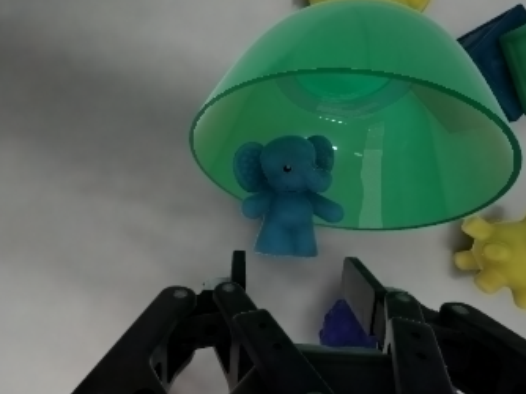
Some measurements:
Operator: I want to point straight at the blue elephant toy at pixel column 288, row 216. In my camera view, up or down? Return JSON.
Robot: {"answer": "up"}
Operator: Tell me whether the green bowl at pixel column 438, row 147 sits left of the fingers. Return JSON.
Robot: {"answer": false}
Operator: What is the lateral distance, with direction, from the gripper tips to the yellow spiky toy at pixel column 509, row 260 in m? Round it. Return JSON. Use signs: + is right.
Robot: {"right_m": 0.16}
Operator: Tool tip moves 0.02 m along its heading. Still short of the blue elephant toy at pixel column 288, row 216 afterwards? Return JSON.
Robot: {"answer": true}
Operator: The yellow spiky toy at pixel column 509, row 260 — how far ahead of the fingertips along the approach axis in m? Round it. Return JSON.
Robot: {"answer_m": 0.04}
